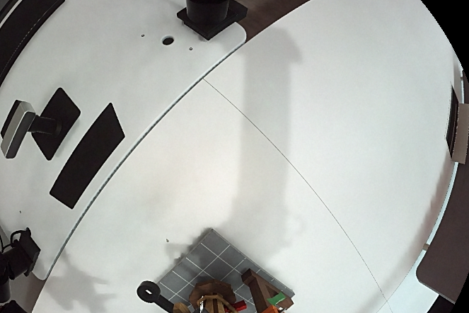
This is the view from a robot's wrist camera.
(1) From the tips of the fingers, how far is it to the point at <299, 253> (centimetres)?
Solution: 20
(2) How far does the point at <119, 284> sit from the gripper fingertips (centimetres)?
Solution: 22
(3) right of the claw: the point at <135, 158>? Write 1 for yes and 0 for no.
Solution: 0
(4) The point at <135, 158>: does the gripper go up or down in its camera picture to point straight at it?
Solution: up
